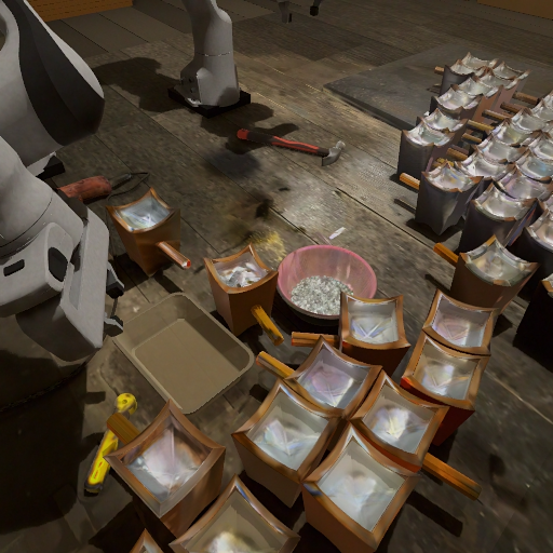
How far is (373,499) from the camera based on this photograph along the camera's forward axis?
1.541 ft

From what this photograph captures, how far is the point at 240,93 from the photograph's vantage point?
1.365 m

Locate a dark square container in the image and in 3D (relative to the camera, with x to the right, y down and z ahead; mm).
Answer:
(483, 214), at (385, -116, 812)

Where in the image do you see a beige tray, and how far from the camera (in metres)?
[186,369], 0.681 metres

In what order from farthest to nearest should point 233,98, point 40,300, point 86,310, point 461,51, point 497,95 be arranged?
1. point 461,51
2. point 233,98
3. point 497,95
4. point 86,310
5. point 40,300

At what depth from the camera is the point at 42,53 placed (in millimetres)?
392

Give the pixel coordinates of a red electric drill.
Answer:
[96,187]

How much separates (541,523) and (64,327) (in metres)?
0.599

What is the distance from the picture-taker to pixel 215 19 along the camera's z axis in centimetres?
115.3

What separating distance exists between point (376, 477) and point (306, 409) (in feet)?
0.344

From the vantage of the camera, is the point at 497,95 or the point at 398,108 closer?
the point at 497,95

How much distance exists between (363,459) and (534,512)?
24.9 centimetres

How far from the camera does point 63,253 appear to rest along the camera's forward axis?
0.410 metres

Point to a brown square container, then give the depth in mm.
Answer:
[390, 430], 535 mm

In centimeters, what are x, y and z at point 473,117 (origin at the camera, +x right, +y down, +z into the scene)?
(51.6, -41.7, 114.3)

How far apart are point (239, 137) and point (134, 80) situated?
0.555 meters

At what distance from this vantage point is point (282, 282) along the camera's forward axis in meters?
0.778

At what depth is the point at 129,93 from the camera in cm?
141.6

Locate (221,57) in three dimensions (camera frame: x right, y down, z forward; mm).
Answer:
(-153, -614, 1226)

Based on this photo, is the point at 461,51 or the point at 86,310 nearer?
the point at 86,310

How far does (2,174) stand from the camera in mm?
365
